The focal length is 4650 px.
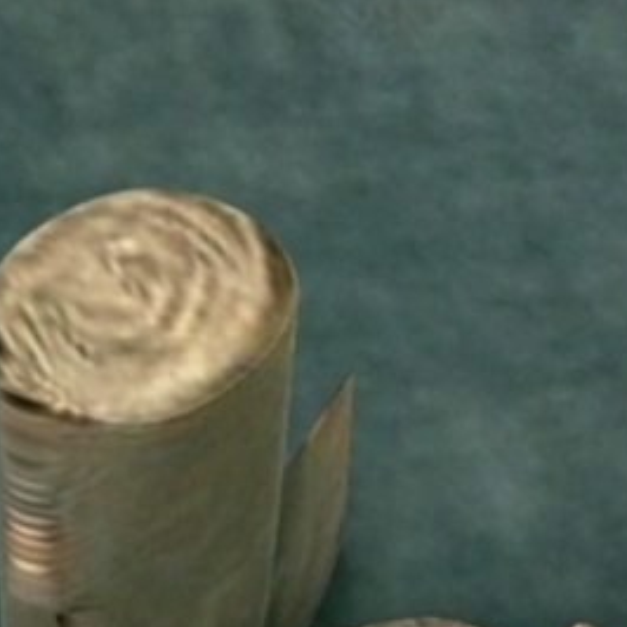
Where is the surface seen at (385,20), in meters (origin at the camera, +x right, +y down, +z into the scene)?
(0.020, -0.081, 1.279)

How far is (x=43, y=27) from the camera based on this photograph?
50.05 inches

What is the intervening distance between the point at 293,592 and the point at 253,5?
0.22 m

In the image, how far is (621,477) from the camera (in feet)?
3.86

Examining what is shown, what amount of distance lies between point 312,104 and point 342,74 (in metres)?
0.01

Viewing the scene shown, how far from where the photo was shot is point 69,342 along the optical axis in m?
1.03

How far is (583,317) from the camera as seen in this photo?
47.71 inches

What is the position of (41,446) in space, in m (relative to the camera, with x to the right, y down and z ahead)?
(-0.060, 0.030, 1.034)

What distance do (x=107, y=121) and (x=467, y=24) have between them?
106 millimetres

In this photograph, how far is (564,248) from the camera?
1.23 meters

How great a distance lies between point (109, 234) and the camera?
41.46 inches

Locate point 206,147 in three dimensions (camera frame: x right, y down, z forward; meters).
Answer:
(-0.029, -0.044, 1.245)

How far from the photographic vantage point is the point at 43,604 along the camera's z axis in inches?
42.42

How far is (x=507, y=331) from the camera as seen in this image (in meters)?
1.21

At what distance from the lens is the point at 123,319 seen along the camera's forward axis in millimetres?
1036
